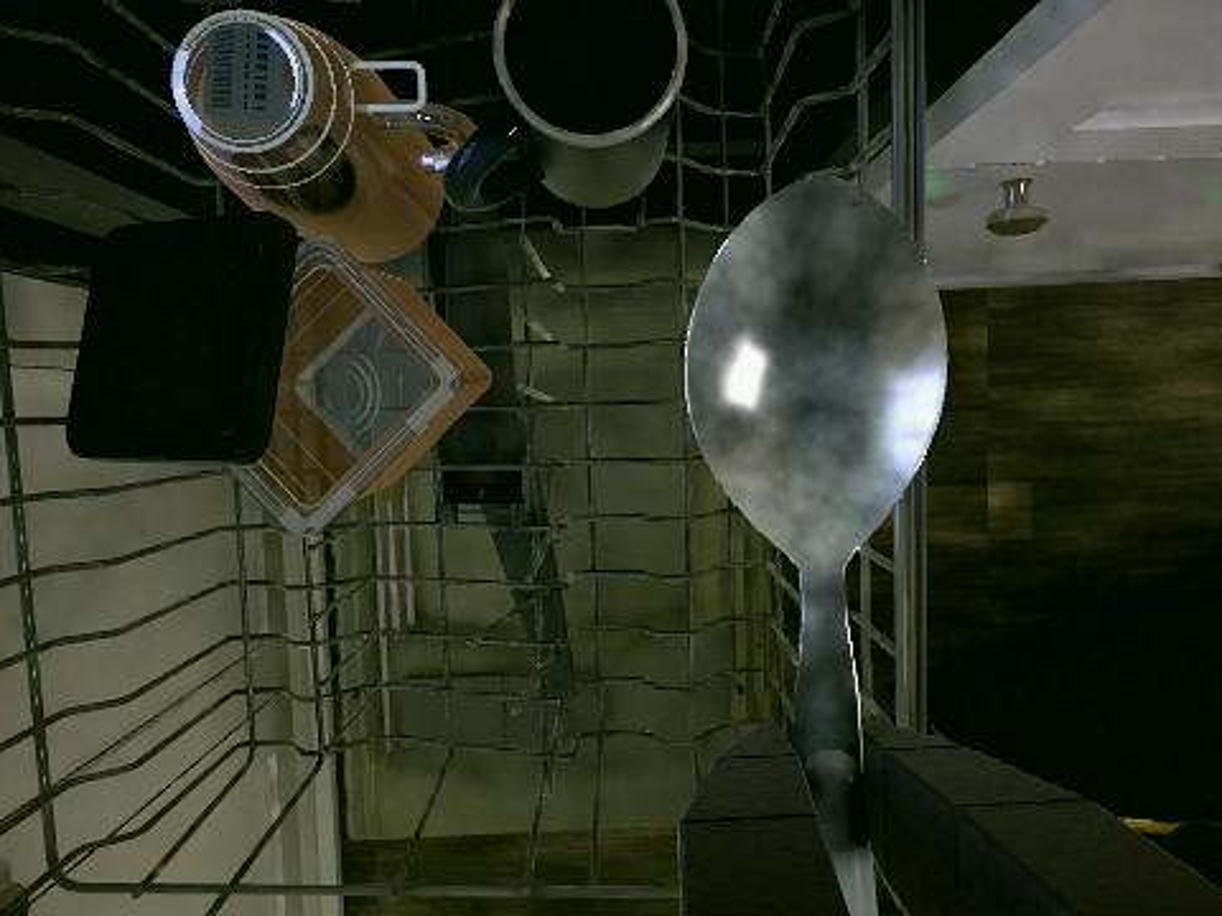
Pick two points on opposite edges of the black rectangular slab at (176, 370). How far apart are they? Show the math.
Physical span ≈ 9.9 cm
Edge pixels: (164, 462), (198, 216)
Span in the image = √((198 - 164)² + (462 - 216)²) = 248 px
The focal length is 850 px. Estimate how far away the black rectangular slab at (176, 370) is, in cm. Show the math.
Depth = focal length · physical span / span in the image = 850 · 9.9 / 248 = 33.9 cm
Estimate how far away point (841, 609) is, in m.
0.13
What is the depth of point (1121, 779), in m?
0.89
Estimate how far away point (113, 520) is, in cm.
66.6
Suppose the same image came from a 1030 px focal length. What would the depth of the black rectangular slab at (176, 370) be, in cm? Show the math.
Depth = focal length · physical span / span in the image = 1030 · 9.9 / 248 = 41.1 cm
